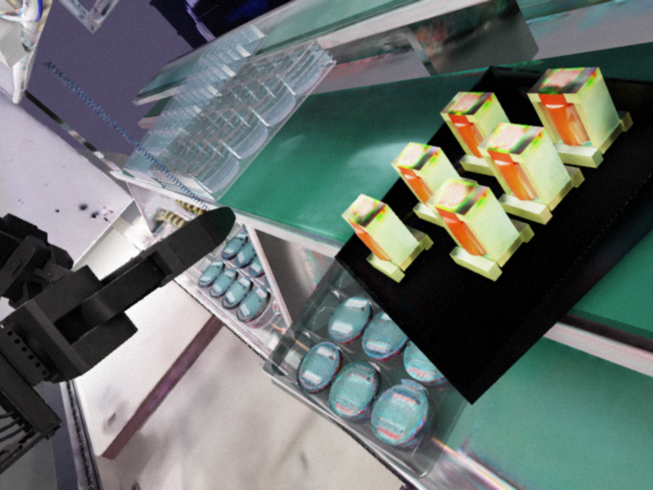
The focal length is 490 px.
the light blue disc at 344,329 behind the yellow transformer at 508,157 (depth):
30.7 cm
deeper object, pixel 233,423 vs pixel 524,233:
pixel 233,423
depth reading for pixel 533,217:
27.7 cm
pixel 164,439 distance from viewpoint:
91.4 cm
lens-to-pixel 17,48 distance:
42.0 cm
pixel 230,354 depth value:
95.4 cm
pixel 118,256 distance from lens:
174.5 cm
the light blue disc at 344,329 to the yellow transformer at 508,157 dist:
34.7 cm
